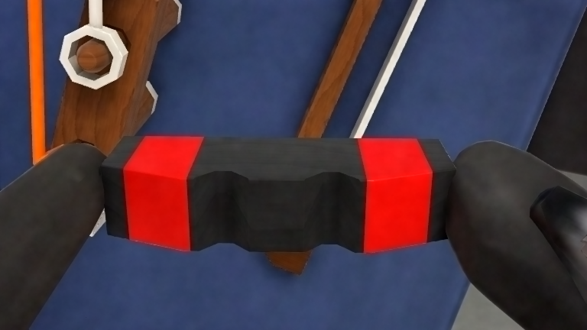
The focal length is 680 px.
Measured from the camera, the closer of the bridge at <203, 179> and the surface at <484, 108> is the bridge at <203, 179>.
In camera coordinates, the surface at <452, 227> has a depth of 0.102 m.
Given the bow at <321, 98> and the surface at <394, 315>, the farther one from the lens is the surface at <394, 315>.
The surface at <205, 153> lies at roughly 0.107 m from the camera.
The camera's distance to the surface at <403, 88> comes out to 0.276 m.
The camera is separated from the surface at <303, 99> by 0.279 m.
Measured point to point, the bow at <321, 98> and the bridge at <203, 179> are 0.172 m apart.
